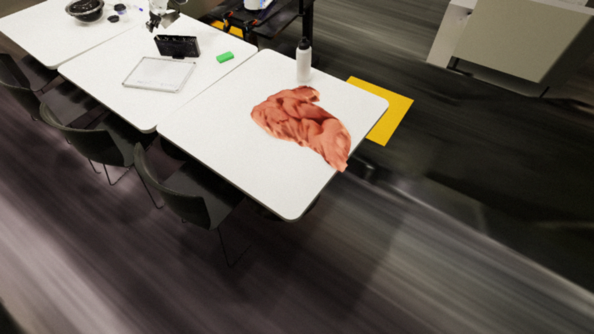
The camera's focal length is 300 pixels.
* **point (142, 109) range from camera:** 1.62 metres.
* **estimated 3D distance, the red cloth located at (325, 133) to the white bottle located at (304, 73):** 0.45 metres.
* **the black open box located at (177, 53) z distance from camera:** 1.87 metres.
* **nearest to cam (the red cloth located at (325, 133)|point (29, 40)):** The red cloth located at (325, 133).
* **lens-to-chair located at (190, 200) distance:** 1.28 metres.
